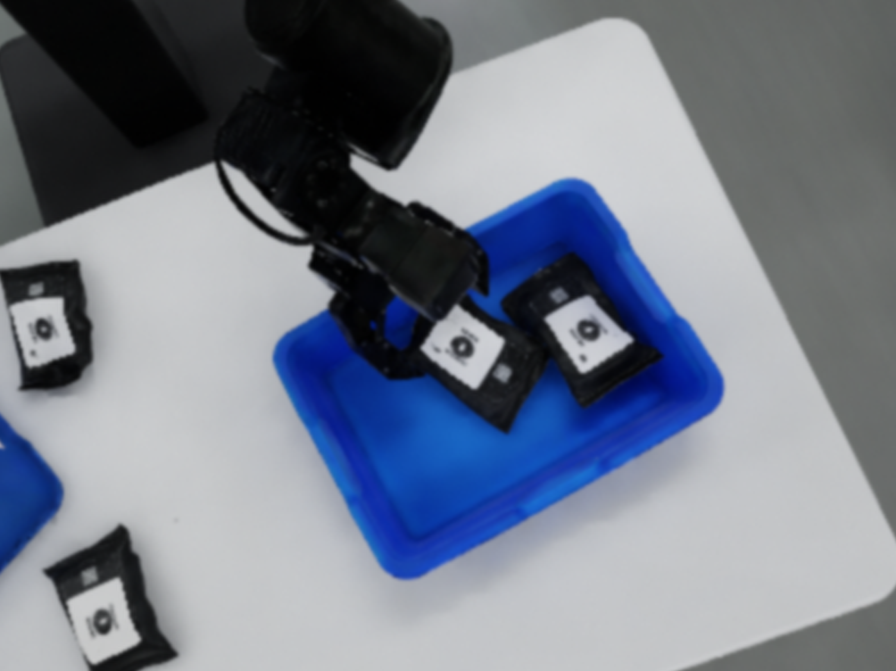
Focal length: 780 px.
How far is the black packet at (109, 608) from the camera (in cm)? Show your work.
True size ≈ 12.3 cm
Edges: (84, 548), (136, 670)
Size in pixels = √((136 - 84)² + (670 - 548)²) = 133 px
Depth = focal length · true size / size in pixels = 780 · 12.3 / 133 = 72.1 cm
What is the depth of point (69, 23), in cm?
107.1
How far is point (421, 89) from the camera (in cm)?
51.3
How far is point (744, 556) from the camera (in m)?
0.682
